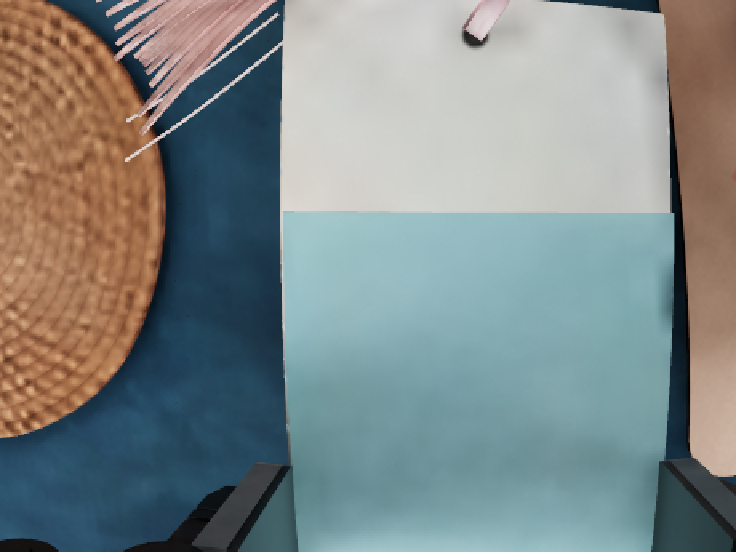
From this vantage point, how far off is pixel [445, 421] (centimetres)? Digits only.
11.3

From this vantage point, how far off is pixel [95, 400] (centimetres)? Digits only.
20.4

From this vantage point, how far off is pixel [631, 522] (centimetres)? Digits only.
11.0

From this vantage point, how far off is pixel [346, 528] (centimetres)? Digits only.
11.6

